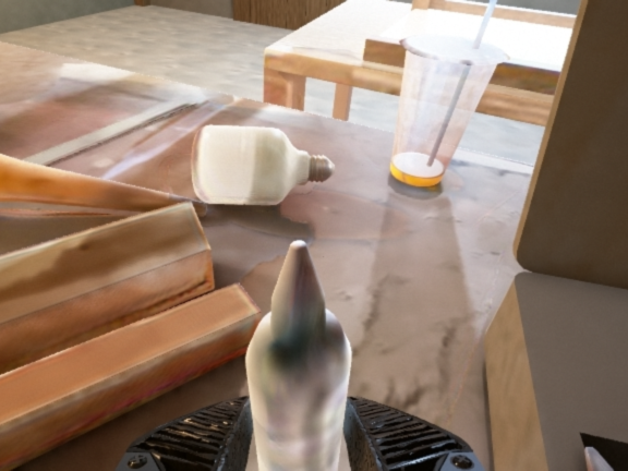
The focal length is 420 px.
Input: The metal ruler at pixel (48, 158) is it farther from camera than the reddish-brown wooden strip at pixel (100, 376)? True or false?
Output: True.
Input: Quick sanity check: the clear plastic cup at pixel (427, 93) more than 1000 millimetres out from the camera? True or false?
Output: False.
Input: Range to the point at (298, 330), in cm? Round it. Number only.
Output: 11
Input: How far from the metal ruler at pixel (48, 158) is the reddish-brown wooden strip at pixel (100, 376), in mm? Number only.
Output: 340
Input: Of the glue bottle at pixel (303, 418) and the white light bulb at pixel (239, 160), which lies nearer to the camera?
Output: glue bottle
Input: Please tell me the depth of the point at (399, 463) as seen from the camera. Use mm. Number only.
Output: 105
